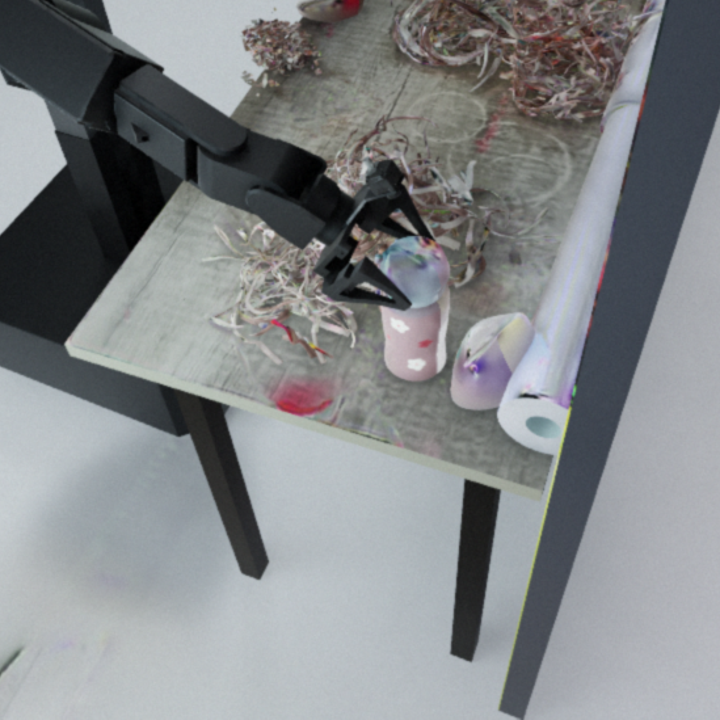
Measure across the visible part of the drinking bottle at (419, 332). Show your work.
True span ≈ 6.7 cm
Edges: (385, 335), (445, 331)
Apparent span = sqrt((445 - 385)^2 + (335 - 331)^2) = 60 px
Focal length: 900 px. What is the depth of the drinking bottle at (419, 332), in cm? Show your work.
Distance = focal length * true span / apparent span = 900 * 6.7 / 60 = 100.5 cm
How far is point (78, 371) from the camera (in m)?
1.862
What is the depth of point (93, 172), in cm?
171.8
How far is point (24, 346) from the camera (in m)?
1.887
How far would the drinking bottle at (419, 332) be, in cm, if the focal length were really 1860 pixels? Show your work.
Distance = focal length * true span / apparent span = 1860 * 6.7 / 60 = 207.7 cm
